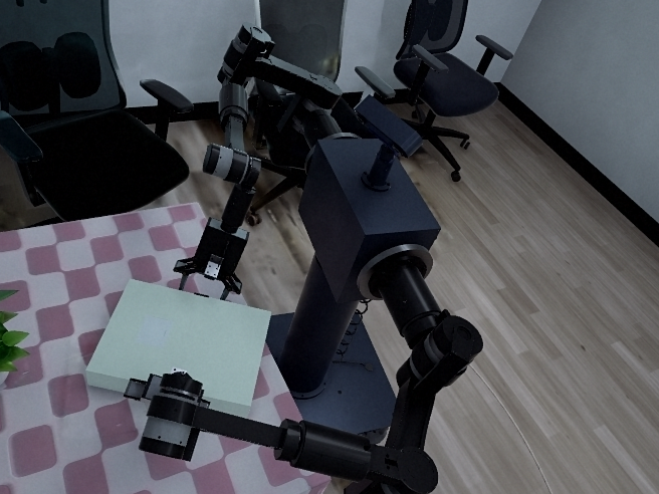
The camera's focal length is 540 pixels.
What depth does the camera see the chair located at [55, 134] at?
[A] 3.3ft [B] 1.7ft [C] 6.6ft
Answer: [C]
how far away is the spot at pixel [312, 181] from the camera in this shot
[A] 4.2ft [B] 7.3ft
Answer: [A]
What's the z-distance of the spot at pixel [638, 484] from the camera?
[A] 13.5ft [B] 6.9ft
Answer: [B]
